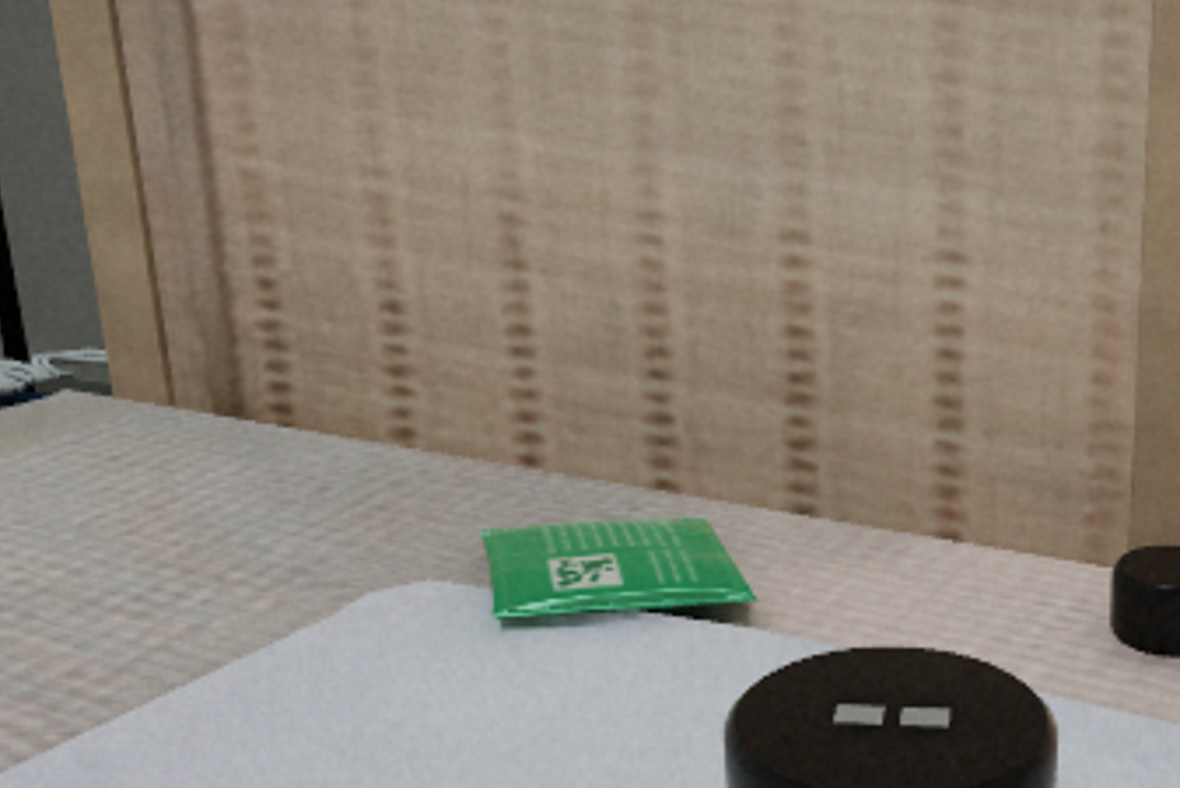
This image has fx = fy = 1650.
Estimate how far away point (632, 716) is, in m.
0.443
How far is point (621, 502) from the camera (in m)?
0.618
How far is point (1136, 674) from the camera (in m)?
0.472
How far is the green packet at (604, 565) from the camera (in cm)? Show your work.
Real size ≈ 7.7 cm
Edge pixels: (490, 573), (731, 558)
Size in the image = √((731 - 490)² + (573 - 558)²) = 241 px
Depth = focal length · real size / size in the image = 1650 · 7.7 / 241 = 52.7 cm
